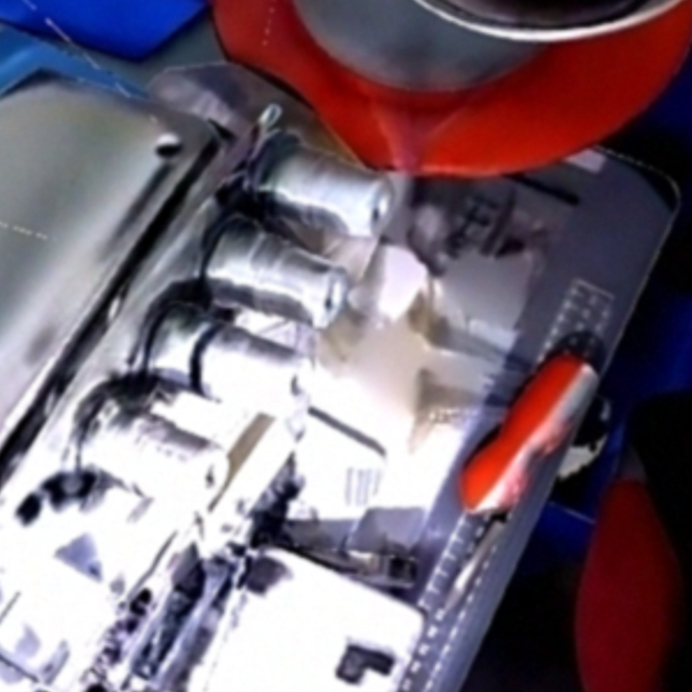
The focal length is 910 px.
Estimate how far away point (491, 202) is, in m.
0.550
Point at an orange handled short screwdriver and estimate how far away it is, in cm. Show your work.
Location: (491, 464)
Edges: (470, 512), (583, 361)
Span in the image = √((583 - 470)² + (512 - 361)²) = 189 px
True span ≈ 10.2 cm
Distance from the camera = focal length · true span / span in the image = 910 · 10.2 / 189 = 49.1 cm
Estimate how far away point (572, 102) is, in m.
0.464
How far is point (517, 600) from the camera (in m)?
1.225
